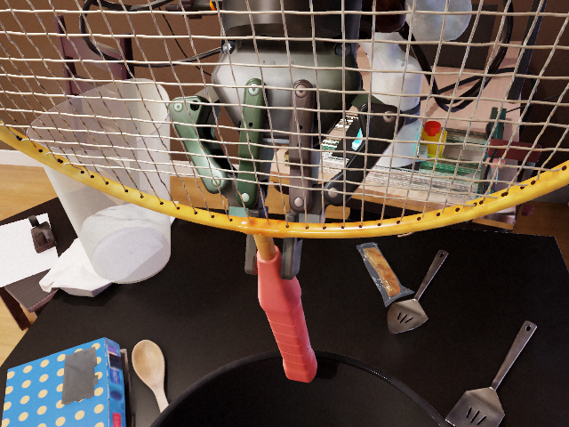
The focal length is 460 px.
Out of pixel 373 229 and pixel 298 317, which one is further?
pixel 298 317

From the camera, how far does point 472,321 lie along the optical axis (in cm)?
78.9

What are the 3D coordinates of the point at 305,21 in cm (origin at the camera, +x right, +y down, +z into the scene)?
(1.0, -9.0, 21.6)

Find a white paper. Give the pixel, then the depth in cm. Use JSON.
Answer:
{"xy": [18, 254], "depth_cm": 142.0}

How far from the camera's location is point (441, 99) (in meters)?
0.405

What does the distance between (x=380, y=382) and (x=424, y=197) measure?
2.411 ft

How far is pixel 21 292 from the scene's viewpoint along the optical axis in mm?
1296

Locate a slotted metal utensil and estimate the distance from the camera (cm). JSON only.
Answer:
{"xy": [411, 310], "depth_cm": 80.9}

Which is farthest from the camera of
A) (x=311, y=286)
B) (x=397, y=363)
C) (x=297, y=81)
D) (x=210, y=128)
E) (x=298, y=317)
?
(x=311, y=286)

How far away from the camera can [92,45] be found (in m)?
0.331

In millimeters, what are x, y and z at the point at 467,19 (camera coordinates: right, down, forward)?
(353, -376, 906)

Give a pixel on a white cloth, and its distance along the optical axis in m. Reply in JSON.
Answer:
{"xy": [82, 275], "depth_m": 0.862}

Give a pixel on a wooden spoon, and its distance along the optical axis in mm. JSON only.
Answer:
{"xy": [153, 374], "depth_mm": 722}

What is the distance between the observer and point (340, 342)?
30.07 inches

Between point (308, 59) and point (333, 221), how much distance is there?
784mm

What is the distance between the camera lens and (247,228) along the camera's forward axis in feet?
0.755

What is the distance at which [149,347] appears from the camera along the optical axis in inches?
29.84

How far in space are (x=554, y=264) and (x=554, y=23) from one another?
132.3 centimetres

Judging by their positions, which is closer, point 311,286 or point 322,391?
point 322,391

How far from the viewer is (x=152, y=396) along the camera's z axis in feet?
2.292

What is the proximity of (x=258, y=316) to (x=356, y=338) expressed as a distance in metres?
0.174

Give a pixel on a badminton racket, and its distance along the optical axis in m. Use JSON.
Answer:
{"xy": [269, 261], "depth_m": 0.251}

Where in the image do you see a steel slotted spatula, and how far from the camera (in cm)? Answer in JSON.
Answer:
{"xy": [481, 397], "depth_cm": 67.9}
